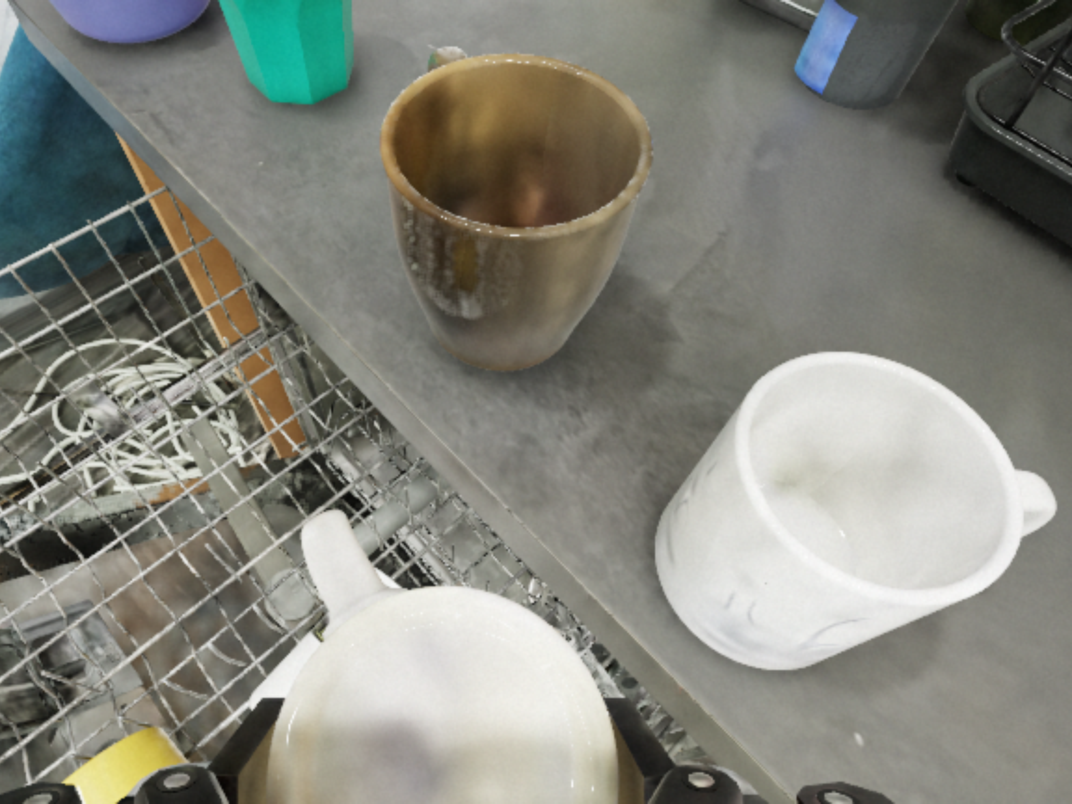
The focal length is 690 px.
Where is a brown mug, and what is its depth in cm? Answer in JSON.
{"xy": [488, 187], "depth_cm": 32.5}
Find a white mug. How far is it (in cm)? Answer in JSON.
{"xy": [868, 535], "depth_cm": 26.4}
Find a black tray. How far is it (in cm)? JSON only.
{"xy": [1022, 164], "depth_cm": 35.0}
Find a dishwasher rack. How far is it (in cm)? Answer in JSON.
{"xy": [291, 590], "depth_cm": 55.2}
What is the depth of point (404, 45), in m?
0.458
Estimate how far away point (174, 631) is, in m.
0.698
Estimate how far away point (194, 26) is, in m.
0.466
